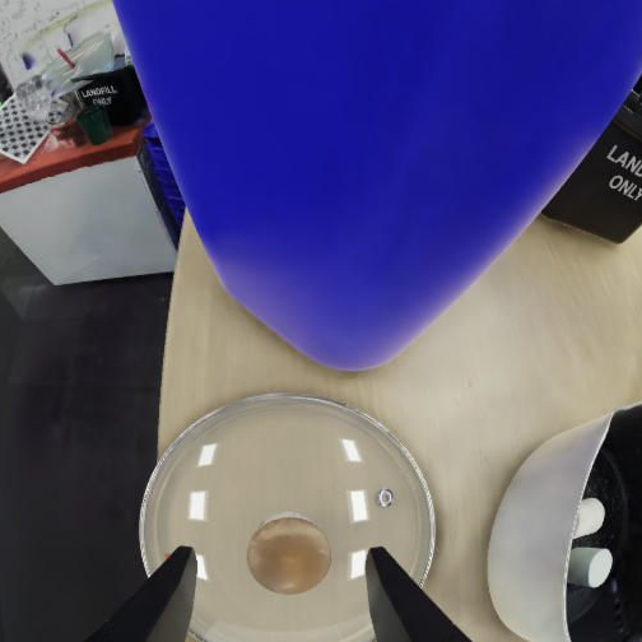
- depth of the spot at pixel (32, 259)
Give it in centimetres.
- The spot at pixel (32, 259) has a depth from the camera of 86.1 cm.
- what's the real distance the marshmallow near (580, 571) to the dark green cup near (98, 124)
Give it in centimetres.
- The estimated distance from the dark green cup near (98, 124) to the marshmallow near (580, 571) is 97.7 cm.
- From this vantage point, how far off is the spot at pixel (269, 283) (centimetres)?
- The distance from the camera to the spot at pixel (269, 283) is 15.5 cm.
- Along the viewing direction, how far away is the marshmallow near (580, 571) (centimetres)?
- From the lens, the marshmallow near (580, 571) is about 14.0 cm away.
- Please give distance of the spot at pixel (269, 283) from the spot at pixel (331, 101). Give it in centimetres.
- In the real scene, the spot at pixel (269, 283) and the spot at pixel (331, 101) are separated by 10.2 cm, point to point.
